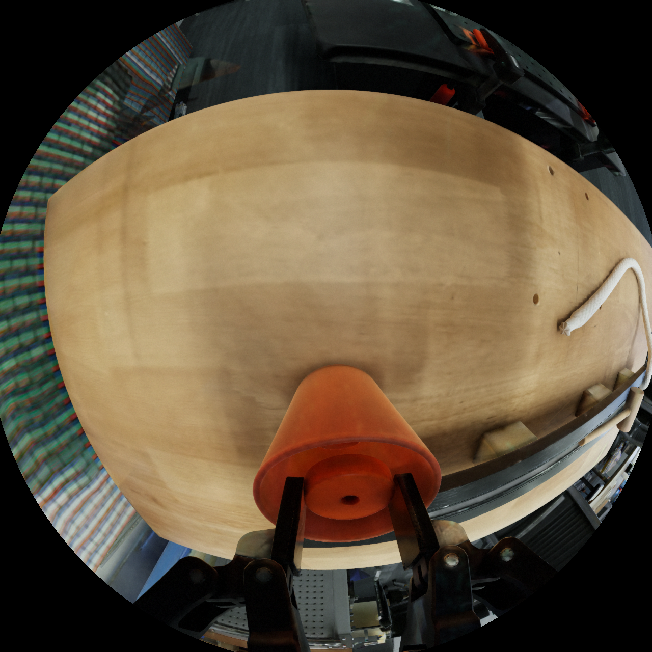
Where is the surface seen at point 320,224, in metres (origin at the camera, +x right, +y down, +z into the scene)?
(-0.003, -0.060, 0.129)

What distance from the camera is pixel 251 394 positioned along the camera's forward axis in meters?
0.154

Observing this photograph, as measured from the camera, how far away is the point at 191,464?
17.5 cm

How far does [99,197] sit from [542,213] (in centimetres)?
39.0

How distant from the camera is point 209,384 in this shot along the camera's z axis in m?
0.153

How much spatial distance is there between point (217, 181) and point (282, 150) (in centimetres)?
4.7

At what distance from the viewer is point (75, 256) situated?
12.5 centimetres

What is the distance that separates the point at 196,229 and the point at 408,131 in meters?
0.157

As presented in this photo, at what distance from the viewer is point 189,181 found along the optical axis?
4.68 inches

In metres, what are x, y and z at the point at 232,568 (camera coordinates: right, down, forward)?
(-0.027, 0.071, 0.038)

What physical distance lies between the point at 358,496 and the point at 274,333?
0.104 m

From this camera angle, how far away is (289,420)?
91 mm

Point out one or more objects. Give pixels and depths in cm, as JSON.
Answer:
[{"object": "white string", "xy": [576, 317], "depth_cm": 13.0}]

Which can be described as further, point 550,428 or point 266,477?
point 550,428

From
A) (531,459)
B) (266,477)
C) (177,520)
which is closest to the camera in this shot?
(266,477)

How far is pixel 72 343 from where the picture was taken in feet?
0.478

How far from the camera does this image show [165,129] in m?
0.105

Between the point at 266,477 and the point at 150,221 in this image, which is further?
the point at 150,221
